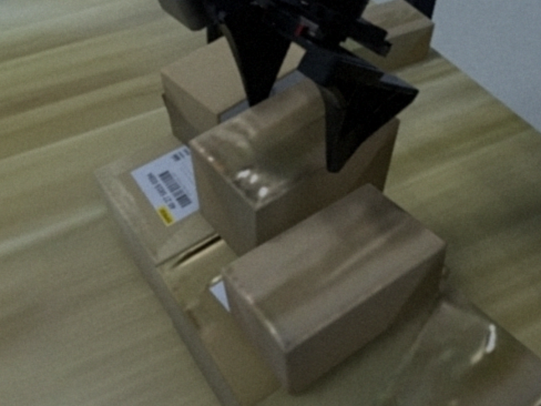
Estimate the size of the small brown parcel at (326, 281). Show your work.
True size ≈ 14.3 cm
Edges: (248, 338), (416, 218)
Size in the image = √((416 − 248)² + (338 − 218)²) = 206 px
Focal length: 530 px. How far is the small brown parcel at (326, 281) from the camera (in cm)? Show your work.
Depth = focal length × true size / size in the image = 530 × 14.3 / 206 = 36.8 cm
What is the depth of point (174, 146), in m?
0.525
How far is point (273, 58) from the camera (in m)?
0.409
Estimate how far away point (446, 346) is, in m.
0.355
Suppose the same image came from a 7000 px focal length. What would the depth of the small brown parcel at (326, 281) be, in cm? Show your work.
Depth = focal length × true size / size in the image = 7000 × 14.3 / 206 = 485.9 cm
